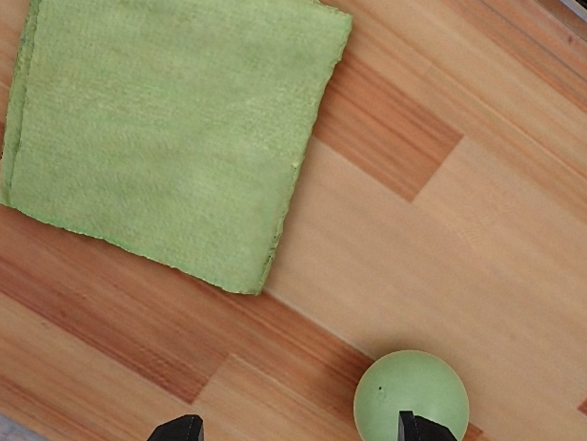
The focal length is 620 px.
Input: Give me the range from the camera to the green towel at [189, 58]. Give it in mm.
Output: It's 203 mm away.
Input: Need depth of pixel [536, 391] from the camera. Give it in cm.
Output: Close to 24.7 cm.
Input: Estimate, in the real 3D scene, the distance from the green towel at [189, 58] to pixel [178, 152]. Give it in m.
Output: roughly 0.031 m
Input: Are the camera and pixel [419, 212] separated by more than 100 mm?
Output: yes
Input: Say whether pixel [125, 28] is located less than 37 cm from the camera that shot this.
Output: yes
